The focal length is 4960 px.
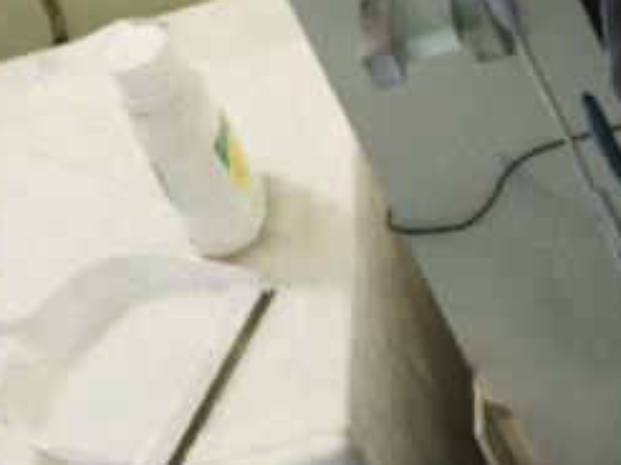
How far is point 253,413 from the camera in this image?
438.2cm

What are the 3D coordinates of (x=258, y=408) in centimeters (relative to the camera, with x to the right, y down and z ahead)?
(-4.6, 15.5, 438.4)

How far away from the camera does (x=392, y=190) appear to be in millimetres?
4165

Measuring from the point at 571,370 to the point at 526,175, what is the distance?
230mm

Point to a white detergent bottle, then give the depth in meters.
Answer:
[208,180], 4.496 meters

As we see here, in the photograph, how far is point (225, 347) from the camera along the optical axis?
4.448 meters

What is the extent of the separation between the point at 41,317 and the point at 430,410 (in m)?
0.375

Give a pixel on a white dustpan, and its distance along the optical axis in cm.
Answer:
(132, 382), 447.0 cm

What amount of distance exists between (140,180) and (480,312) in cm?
53.5

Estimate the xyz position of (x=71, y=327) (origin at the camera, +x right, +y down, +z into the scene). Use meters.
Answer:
(-0.218, 0.086, 4.529)

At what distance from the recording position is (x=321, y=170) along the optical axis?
4.587 meters

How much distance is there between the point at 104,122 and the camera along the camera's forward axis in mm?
4754

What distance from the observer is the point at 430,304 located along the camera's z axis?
185.13 inches

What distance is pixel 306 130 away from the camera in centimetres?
464.1

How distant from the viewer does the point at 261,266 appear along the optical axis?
4.524m
